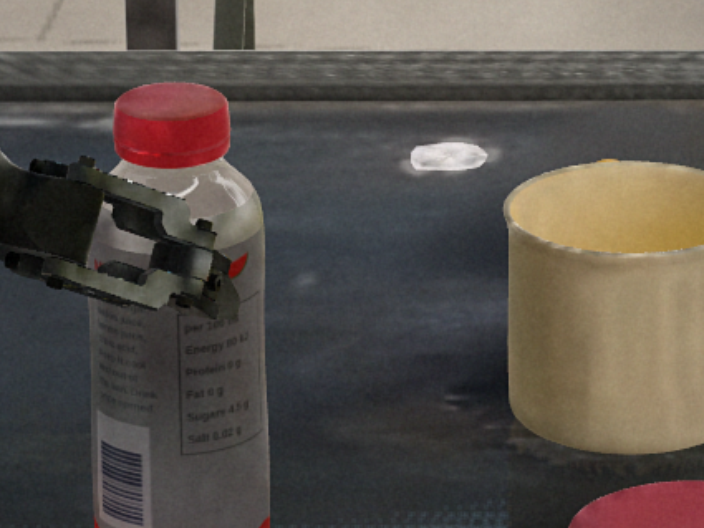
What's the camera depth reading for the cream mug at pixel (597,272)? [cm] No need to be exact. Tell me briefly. 202 centimeters, roughly.
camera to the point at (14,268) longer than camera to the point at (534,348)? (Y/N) N
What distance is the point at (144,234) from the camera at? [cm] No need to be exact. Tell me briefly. 178 centimeters or so.
